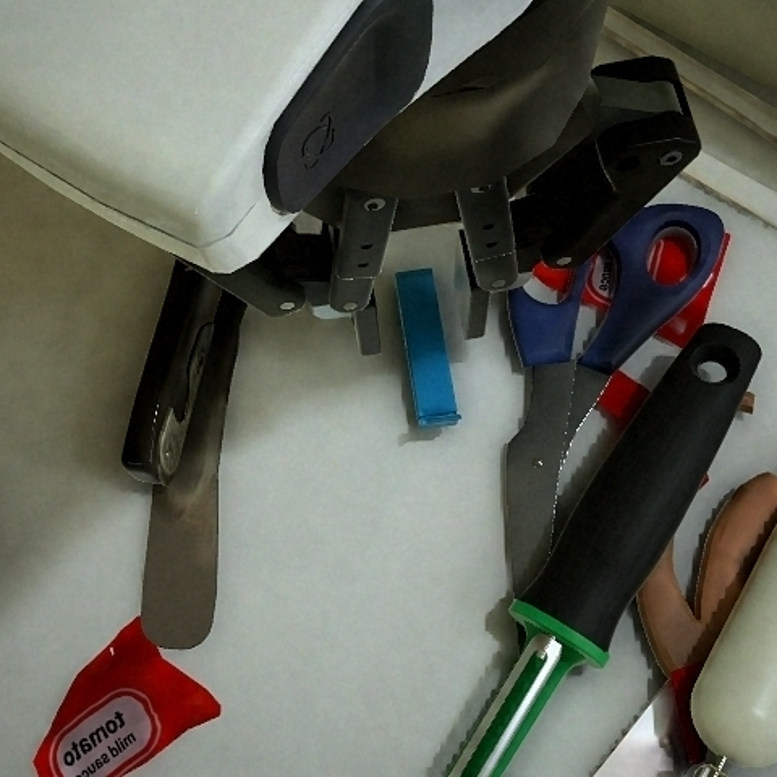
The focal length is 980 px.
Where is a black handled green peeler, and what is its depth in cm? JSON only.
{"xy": [675, 460], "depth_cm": 29.0}
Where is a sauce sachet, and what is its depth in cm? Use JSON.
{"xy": [118, 693], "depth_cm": 30.3}
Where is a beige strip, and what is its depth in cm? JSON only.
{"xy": [743, 106], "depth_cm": 36.3}
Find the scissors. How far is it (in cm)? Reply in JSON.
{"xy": [528, 462], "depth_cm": 31.7}
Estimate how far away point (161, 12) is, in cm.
11.5
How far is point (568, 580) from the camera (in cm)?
28.3
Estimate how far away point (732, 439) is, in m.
0.32
